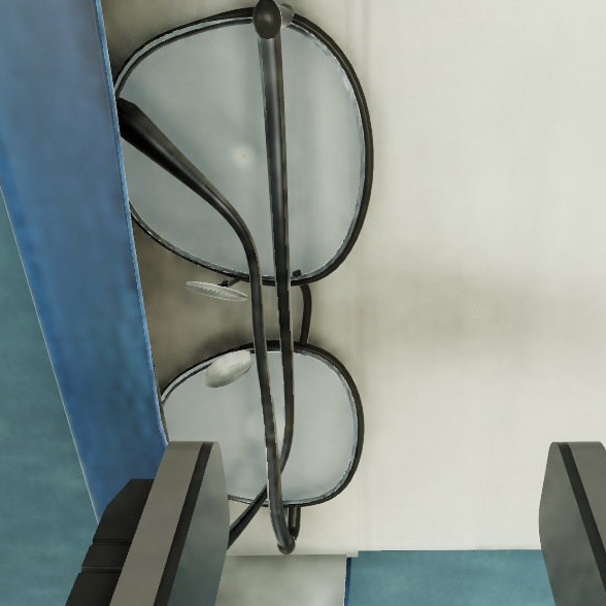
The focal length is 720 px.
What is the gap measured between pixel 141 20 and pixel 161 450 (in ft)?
0.26

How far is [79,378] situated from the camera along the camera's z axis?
13.0cm

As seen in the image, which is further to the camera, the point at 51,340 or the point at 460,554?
the point at 460,554

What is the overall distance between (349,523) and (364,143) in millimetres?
110

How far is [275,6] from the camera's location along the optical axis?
0.11m

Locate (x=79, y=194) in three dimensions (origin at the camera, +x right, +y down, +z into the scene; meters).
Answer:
(-0.033, -0.016, 0.110)

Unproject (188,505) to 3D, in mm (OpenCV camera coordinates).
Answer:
(-15, 26, 99)

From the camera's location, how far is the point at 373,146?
0.438ft

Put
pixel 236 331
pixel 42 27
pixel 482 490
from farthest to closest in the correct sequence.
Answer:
pixel 482 490 > pixel 236 331 > pixel 42 27

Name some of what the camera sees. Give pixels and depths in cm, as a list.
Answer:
- black eyeglasses (312, 423): 17.7 cm

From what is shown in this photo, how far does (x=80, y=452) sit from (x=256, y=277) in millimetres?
47

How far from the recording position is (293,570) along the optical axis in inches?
8.00

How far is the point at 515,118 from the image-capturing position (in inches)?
5.13

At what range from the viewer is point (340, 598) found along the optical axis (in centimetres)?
19.5

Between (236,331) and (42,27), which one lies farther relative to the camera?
(236,331)

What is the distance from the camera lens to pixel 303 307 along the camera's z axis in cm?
15.7

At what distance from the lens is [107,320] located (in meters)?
0.12

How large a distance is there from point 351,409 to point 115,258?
0.07 metres
